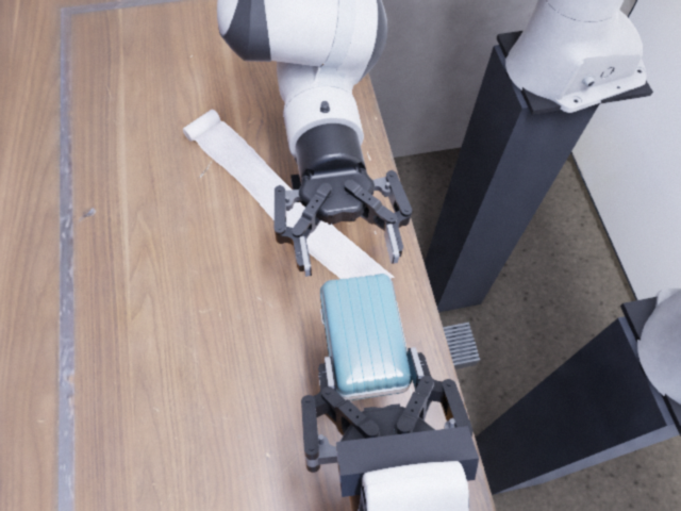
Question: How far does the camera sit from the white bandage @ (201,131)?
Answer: about 86.5 cm

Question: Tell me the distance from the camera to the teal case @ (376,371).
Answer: about 53.4 cm

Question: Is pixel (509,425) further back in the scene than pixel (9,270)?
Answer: yes

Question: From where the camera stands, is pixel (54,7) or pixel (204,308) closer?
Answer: pixel (204,308)

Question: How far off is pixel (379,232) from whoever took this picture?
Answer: about 80.7 cm

